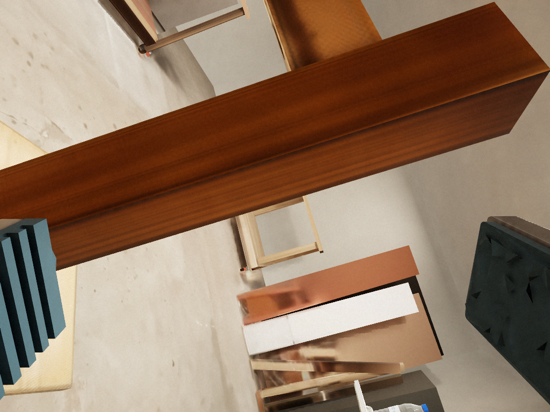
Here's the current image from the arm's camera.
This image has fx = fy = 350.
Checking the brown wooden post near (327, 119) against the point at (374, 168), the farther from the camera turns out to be the point at (374, 168).
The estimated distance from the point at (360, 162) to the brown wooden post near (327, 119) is 3.0 cm.
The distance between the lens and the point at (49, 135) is 134.5 cm.
